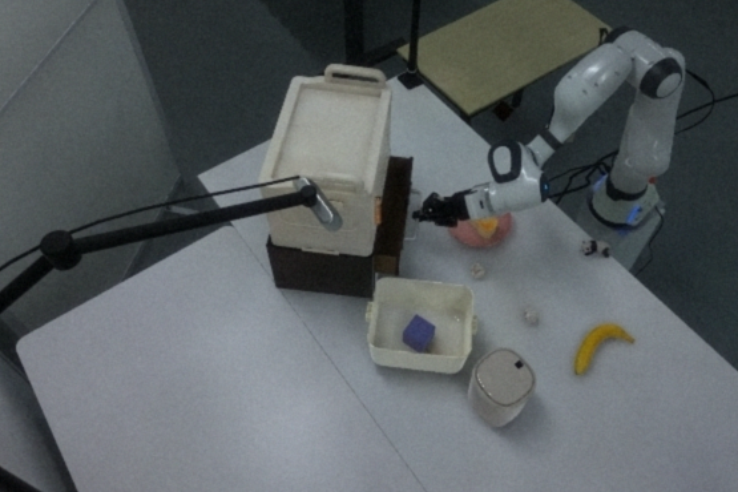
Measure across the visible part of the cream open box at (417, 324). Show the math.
Actual span ≈ 26.2 cm
Opposite edges: (365, 318), (475, 331)
Span in the image = √((475 - 365)² + (331 - 318)²) = 111 px
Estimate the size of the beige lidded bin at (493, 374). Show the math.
Actual span ≈ 17.1 cm
Opposite edges: (473, 408), (527, 363)
Span in the image = √((527 - 473)² + (408 - 363)²) = 70 px
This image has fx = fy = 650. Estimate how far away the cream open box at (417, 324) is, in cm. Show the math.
Depth = focal length · actual span / span in the image = 650 · 26.2 / 111 = 153.4 cm
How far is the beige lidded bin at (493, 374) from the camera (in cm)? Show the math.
Depth = focal length · actual span / span in the image = 650 · 17.1 / 70 = 158.8 cm
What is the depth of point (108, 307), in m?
1.670
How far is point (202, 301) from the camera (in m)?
1.694
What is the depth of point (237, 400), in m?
1.538
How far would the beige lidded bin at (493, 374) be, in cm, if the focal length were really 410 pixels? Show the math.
Depth = focal length · actual span / span in the image = 410 · 17.1 / 70 = 100.2 cm
